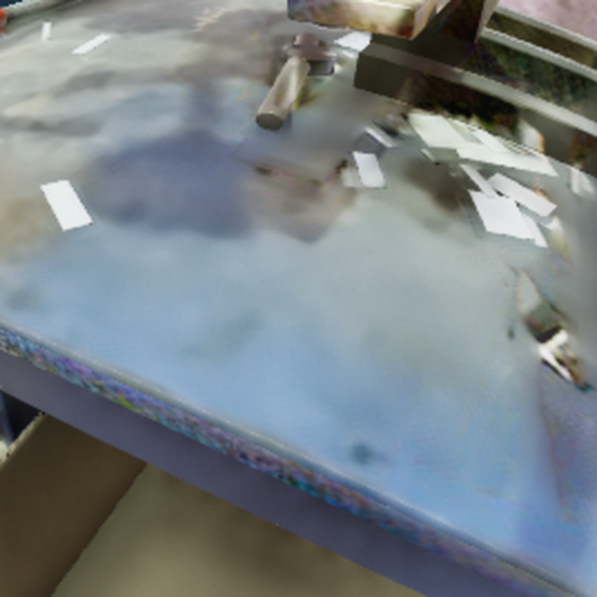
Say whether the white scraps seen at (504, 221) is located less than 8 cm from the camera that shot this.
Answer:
Nope
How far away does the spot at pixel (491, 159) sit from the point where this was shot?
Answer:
Approximately 18.6 cm.
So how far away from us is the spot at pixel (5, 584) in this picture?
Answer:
15.9 cm from the camera.
